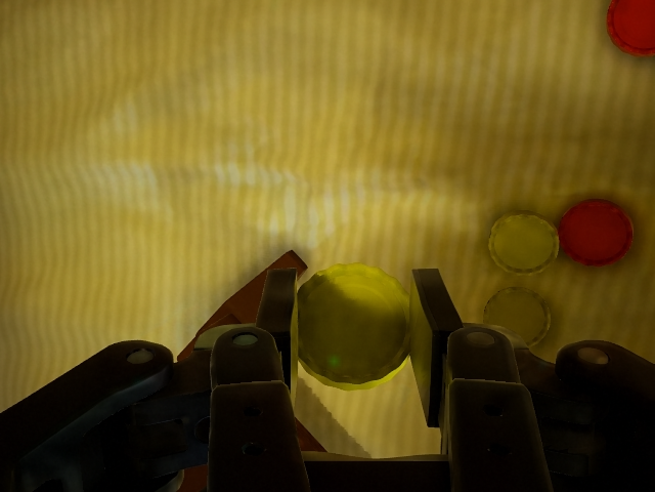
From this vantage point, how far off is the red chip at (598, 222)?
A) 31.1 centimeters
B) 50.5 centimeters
A
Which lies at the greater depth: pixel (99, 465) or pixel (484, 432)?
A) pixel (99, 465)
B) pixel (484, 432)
A
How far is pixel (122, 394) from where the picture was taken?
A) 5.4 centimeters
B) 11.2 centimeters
B
